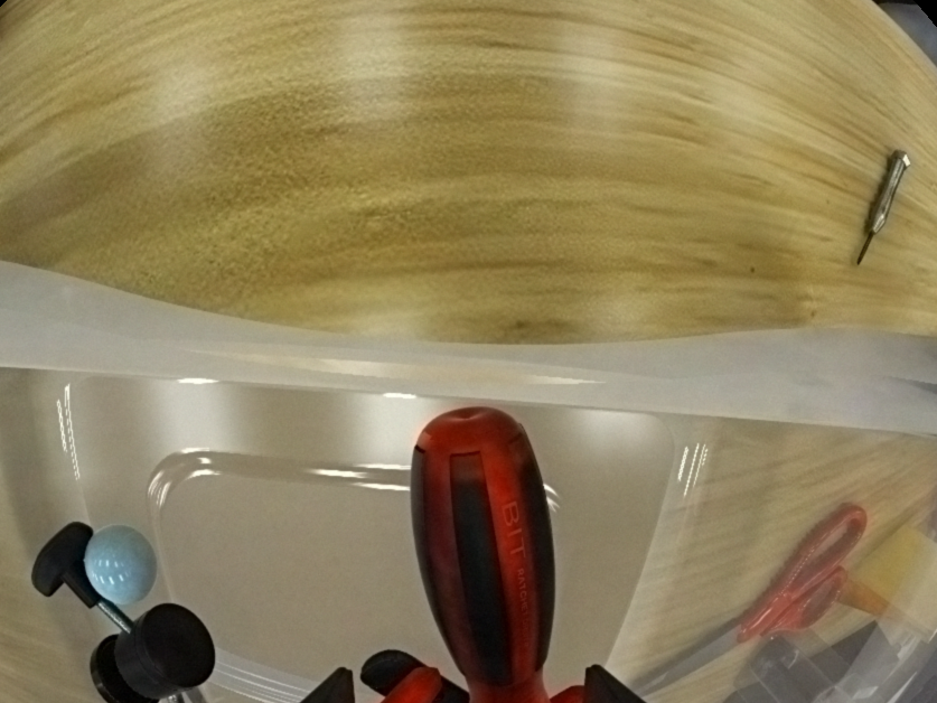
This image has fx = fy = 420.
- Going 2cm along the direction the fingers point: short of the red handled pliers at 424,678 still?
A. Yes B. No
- A
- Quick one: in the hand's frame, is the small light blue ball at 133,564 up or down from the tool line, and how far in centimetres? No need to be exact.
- 2cm up
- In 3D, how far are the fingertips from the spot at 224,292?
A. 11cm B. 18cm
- A
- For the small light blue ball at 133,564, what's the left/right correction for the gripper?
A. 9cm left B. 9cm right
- A
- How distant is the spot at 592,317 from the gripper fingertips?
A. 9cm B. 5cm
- A
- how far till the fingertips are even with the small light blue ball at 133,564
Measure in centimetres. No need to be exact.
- 1cm
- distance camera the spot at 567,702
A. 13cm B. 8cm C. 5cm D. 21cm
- A
